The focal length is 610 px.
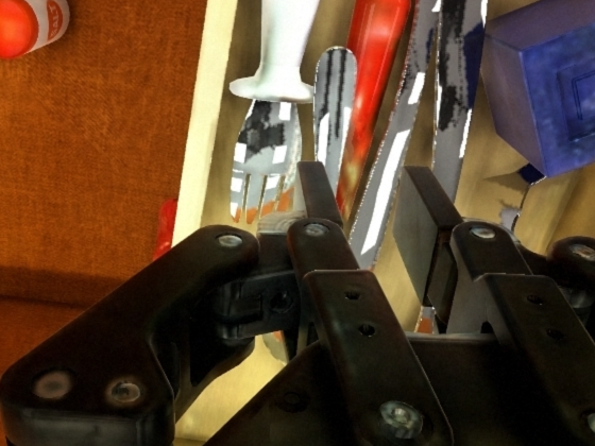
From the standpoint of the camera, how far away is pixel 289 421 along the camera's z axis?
0.272ft

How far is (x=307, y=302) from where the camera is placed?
10.5 centimetres

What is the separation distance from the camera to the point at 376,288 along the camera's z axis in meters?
0.10

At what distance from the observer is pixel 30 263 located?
1.263 ft

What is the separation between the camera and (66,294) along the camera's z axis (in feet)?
1.32

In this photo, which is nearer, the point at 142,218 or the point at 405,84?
the point at 405,84

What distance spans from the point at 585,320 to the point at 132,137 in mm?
272

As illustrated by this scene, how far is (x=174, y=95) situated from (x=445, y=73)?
0.578ft

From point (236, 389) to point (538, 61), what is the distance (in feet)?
0.61

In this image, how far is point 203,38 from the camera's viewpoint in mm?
177

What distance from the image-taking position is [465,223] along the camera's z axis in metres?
0.13

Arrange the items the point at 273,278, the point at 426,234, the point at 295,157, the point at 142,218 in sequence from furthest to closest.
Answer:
the point at 142,218 → the point at 295,157 → the point at 426,234 → the point at 273,278

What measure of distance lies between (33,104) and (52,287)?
5.09 inches

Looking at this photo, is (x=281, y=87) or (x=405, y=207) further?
(x=281, y=87)

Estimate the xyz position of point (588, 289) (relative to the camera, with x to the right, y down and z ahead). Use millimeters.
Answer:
(55, 13, 123)

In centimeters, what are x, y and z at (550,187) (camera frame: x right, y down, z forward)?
(9.7, -1.4, 24.5)

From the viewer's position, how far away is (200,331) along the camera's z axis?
130 mm
